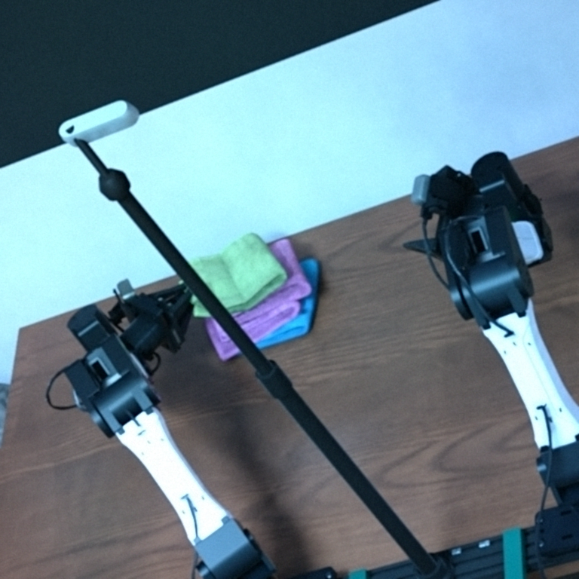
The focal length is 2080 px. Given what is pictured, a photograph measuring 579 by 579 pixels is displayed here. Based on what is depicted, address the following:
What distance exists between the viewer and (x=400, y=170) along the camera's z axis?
11.046 ft

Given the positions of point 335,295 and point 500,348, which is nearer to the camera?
point 500,348

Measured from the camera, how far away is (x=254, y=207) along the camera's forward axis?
3437mm

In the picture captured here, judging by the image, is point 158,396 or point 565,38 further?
point 565,38

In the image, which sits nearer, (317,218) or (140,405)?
(140,405)

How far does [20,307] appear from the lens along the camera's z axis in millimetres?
3629

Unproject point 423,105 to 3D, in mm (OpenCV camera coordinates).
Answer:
(210, -289, 3262)

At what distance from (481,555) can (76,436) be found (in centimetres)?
85.0

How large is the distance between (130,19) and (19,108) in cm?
26.1

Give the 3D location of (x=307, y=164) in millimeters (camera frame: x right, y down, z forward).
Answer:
(30, -201, 3362)

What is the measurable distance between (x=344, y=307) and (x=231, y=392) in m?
0.225

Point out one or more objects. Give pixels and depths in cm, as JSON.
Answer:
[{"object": "purple folded cloth", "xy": [256, 325], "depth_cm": 331.0}]

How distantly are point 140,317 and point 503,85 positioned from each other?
2.199 ft

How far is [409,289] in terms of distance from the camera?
10.683 ft

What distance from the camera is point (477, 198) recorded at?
2.927 metres

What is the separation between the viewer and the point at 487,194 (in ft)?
9.275

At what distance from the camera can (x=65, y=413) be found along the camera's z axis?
11.349ft

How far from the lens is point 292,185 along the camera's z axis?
11.144 feet
